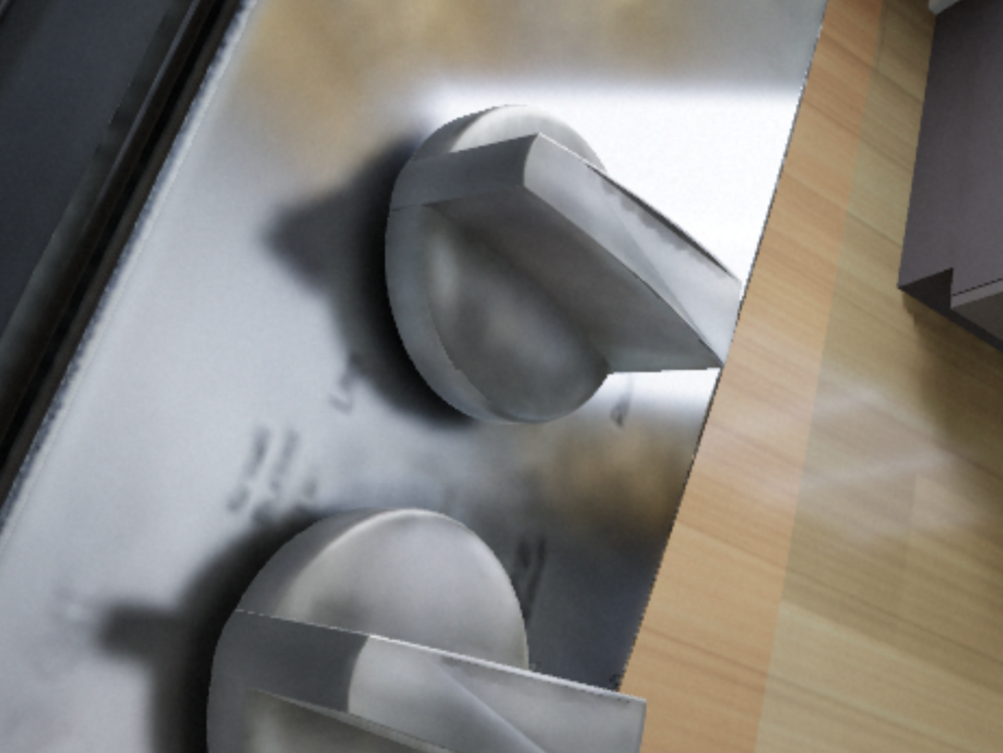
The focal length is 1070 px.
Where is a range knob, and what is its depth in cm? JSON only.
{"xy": [612, 288], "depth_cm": 15.8}
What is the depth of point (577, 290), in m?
0.162
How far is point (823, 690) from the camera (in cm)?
138.0
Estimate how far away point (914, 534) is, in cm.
152.7
